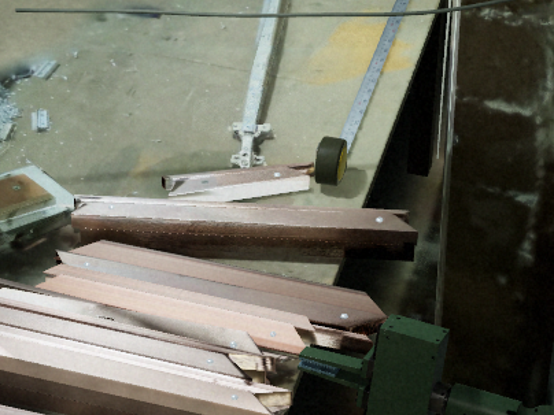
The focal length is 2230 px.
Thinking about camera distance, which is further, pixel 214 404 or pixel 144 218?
pixel 144 218

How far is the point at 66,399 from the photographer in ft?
8.417

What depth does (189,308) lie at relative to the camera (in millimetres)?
2665

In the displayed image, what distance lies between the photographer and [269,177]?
113.98 inches

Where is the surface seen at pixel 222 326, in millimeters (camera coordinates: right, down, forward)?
(-64, 141, 2642)

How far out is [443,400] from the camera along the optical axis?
8.301 feet

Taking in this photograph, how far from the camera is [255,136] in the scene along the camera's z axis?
2.980 m

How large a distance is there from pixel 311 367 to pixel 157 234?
327 millimetres

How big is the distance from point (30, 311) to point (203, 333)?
205 mm

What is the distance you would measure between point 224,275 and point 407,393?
1.073 feet

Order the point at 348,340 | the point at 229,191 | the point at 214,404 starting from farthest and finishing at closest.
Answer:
the point at 229,191 > the point at 348,340 > the point at 214,404

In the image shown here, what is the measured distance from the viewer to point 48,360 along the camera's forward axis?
2546 mm

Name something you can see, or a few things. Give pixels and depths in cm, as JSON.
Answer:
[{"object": "silver bar", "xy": [269, 32], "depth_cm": 317.4}, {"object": "short metal profile", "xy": [188, 186], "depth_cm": 287.7}, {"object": "long copper profile", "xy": [206, 217], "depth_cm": 279.0}, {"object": "brown metal profile", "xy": [258, 280], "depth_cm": 274.6}, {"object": "tape measure", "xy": [325, 166], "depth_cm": 288.0}]

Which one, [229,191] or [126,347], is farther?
[229,191]

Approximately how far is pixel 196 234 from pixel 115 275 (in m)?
0.135

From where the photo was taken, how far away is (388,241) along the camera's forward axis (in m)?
2.789

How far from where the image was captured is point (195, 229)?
2.794 metres

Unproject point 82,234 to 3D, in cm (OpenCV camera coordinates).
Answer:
(-24.4, 3.5, 281.0)
